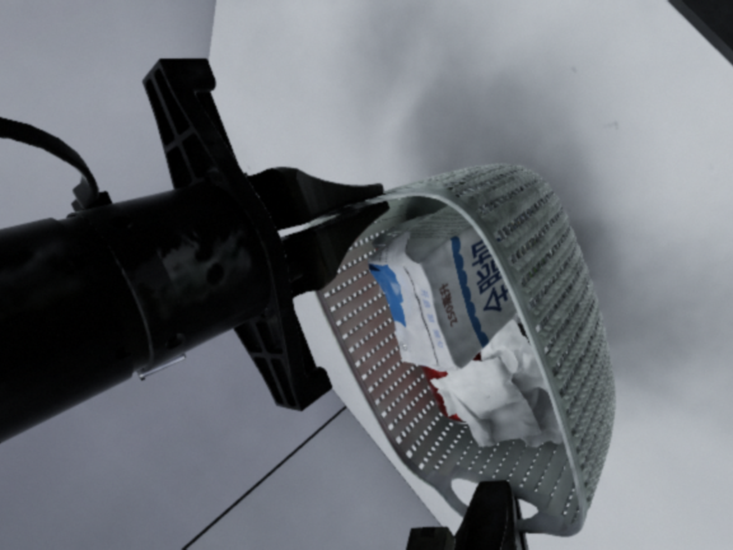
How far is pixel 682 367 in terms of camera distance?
284mm

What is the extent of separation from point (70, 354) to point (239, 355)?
54.9cm

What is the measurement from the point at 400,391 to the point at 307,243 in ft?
0.638

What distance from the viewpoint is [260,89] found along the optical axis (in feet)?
1.505

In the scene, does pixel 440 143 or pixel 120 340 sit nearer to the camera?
pixel 120 340

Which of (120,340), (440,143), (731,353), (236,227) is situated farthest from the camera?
(440,143)

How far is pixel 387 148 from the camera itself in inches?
14.80

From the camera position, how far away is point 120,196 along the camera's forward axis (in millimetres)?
591

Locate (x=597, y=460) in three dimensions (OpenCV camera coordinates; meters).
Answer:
(0.123, 0.098, 0.224)

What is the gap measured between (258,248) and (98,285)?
0.164 feet

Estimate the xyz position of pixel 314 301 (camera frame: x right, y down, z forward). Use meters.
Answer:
(-0.067, 0.035, 0.589)

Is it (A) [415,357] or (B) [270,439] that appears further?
(B) [270,439]

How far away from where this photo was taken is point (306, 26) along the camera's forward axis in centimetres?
37.6

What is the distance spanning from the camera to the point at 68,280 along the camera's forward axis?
12.2 cm

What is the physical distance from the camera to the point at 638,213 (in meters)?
0.260

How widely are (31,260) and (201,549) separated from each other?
1.754ft

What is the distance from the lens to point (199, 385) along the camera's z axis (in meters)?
0.612
